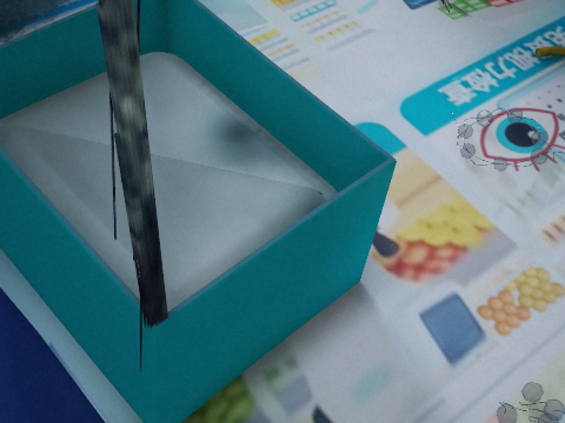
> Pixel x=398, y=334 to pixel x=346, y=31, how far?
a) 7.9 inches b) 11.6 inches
b
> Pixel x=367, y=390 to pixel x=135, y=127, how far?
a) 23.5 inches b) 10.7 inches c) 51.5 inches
b
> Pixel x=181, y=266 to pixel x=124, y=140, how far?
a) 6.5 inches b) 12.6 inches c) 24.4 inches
a
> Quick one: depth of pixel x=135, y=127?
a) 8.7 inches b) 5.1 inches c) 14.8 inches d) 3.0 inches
a
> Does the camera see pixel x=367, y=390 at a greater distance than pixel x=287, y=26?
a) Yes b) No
b
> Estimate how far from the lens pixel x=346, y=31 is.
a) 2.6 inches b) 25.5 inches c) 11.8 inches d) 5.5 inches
b
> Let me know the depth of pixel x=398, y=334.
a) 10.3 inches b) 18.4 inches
b
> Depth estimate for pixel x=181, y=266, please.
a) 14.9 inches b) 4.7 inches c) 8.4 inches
a
